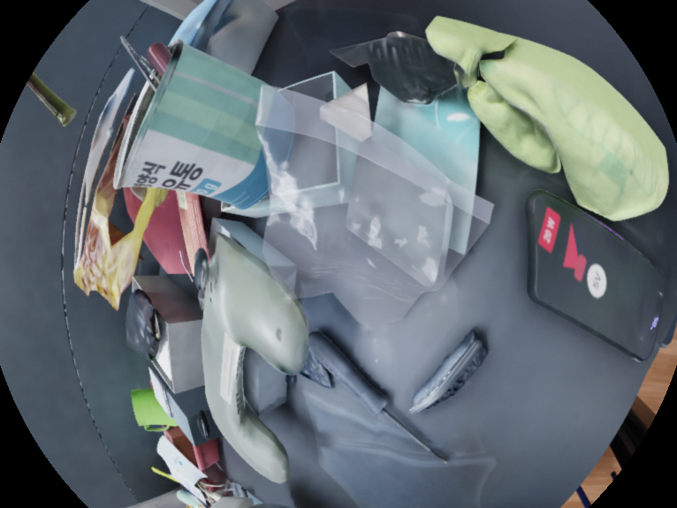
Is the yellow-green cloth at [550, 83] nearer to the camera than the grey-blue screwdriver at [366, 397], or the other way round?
yellow-green cloth
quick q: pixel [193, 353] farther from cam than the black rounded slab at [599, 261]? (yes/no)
Yes
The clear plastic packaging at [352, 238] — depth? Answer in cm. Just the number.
10.8
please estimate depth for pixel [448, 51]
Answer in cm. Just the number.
10.3
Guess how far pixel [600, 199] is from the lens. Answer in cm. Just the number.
7.4
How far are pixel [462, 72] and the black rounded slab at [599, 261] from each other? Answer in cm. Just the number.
13.1
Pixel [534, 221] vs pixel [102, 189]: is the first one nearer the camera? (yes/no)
Yes
